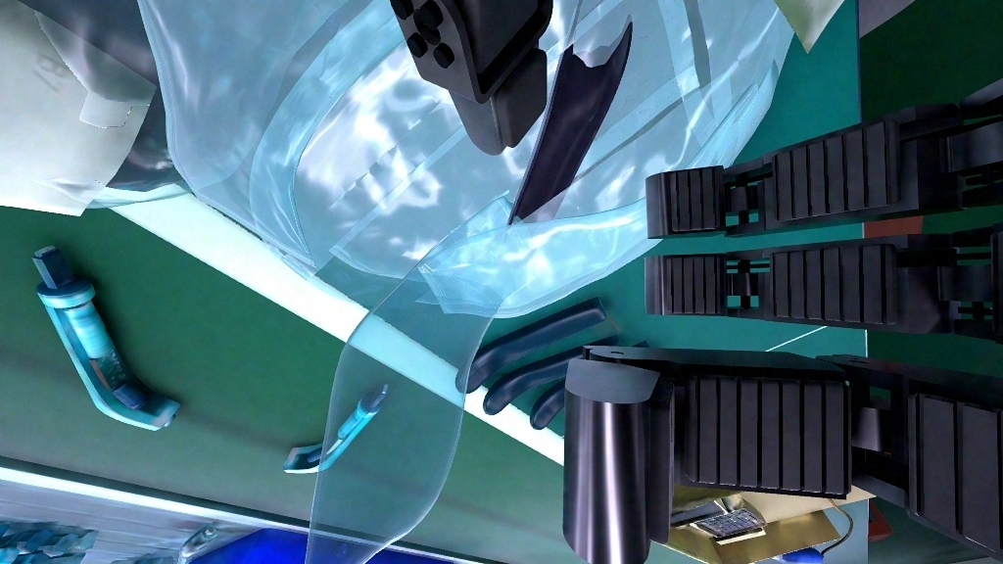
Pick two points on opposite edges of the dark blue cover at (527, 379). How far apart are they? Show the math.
Actual size ≈ 11.7 cm
Edges: (482, 404), (605, 337)
Size in the image = √((605 - 482)² + (404 - 337)²) = 140 px
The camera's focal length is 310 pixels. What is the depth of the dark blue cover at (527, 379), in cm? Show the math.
Depth = focal length · actual size / size in the image = 310 · 11.7 / 140 = 25.9 cm
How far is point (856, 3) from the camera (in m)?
0.13
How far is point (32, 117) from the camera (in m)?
0.08
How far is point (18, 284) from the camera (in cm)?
19.9
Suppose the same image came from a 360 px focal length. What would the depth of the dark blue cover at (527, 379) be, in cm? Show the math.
Depth = focal length · actual size / size in the image = 360 · 11.7 / 140 = 30.1 cm
